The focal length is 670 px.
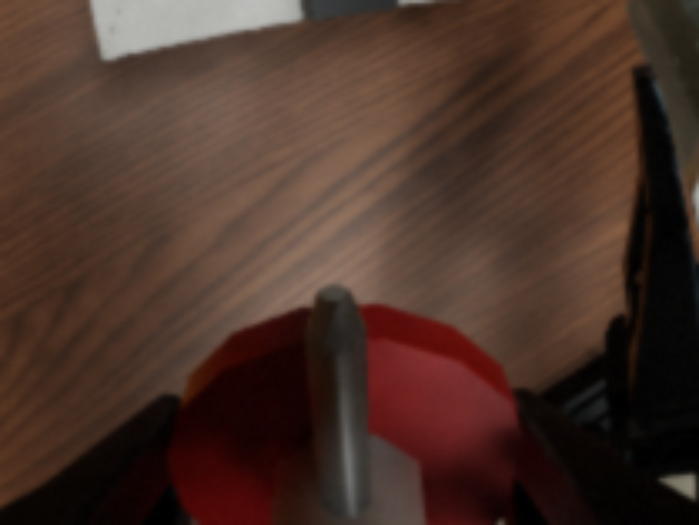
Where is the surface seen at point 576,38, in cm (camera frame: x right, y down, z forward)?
(11.9, -11.5, 31.8)

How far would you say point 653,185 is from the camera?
14.4cm

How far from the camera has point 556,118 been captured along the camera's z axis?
33.2 cm

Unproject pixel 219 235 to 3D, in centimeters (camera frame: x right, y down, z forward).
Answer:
(-6.1, -1.2, 30.7)

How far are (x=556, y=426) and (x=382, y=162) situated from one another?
242 millimetres

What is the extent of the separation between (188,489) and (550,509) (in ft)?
0.169

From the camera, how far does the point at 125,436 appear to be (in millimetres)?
85

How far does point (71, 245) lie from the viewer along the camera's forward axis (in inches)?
11.36

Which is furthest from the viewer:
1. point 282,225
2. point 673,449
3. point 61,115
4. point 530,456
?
point 282,225

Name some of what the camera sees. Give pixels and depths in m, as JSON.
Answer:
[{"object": "stopper", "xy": [292, 483], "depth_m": 0.084}]

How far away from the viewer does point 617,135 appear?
347mm

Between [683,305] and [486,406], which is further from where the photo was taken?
[683,305]

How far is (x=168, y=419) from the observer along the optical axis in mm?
93

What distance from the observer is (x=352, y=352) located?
0.208ft

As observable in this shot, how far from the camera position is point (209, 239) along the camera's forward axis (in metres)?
0.306

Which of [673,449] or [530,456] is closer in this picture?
[530,456]

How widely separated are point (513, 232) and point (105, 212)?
0.208 meters

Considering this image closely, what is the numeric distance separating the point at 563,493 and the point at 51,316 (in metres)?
0.282
